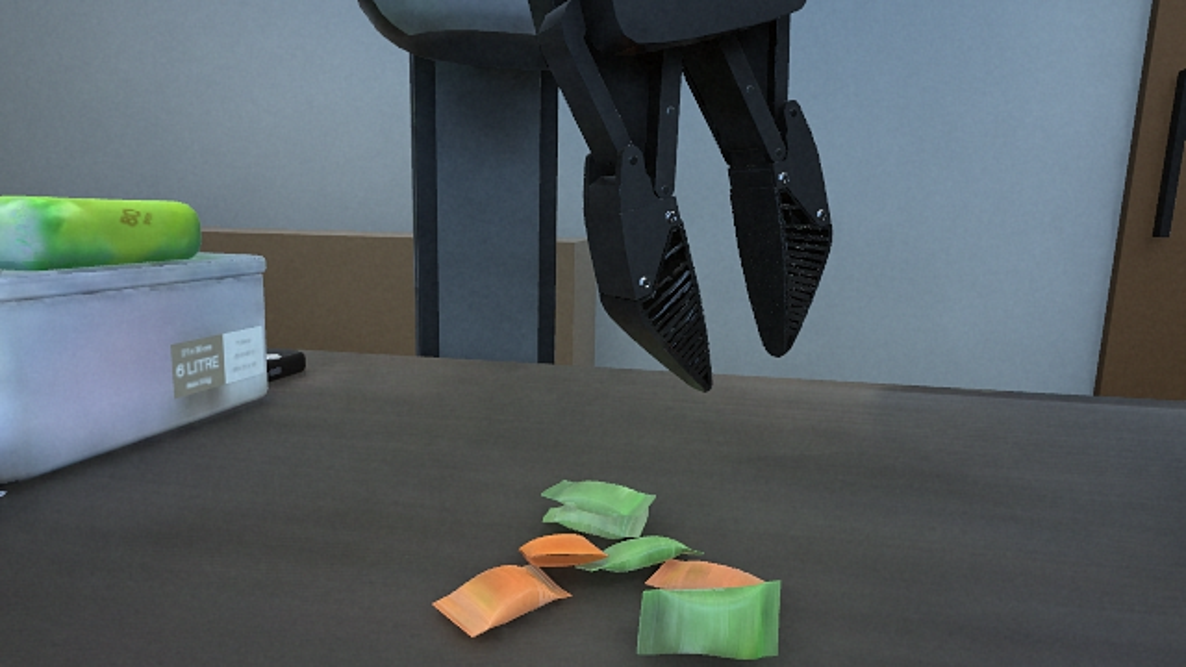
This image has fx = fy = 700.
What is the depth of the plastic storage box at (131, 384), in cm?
41.9
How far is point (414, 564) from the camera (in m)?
0.287
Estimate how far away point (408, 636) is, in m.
0.238
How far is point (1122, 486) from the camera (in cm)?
38.7
